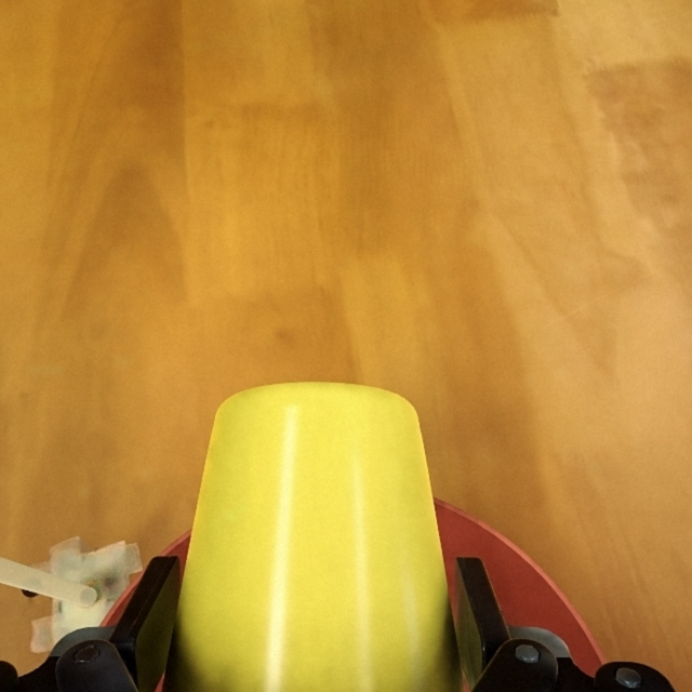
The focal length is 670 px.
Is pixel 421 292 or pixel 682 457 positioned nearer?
pixel 682 457

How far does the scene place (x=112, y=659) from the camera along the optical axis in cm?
13.5

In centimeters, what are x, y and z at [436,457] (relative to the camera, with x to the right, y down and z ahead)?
(4.0, 4.9, 29.4)

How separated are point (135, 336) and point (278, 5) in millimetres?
236

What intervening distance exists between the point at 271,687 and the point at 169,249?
25.2cm

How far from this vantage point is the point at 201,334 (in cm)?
32.3

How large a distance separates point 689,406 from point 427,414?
0.117 meters

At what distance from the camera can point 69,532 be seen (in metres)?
0.286

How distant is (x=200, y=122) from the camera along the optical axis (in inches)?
14.98

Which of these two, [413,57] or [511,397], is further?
[413,57]

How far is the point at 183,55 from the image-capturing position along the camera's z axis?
40.3 cm

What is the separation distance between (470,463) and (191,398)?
130 mm

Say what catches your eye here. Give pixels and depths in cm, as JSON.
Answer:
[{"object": "whitish rod", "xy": [8, 571], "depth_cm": 22.1}]

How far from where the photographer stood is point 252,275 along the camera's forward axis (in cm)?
33.7

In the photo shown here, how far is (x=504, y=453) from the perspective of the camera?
29.4cm

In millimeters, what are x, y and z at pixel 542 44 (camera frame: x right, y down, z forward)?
(116, -178, 397)

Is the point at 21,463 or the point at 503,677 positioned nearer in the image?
the point at 503,677

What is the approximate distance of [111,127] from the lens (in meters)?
0.381
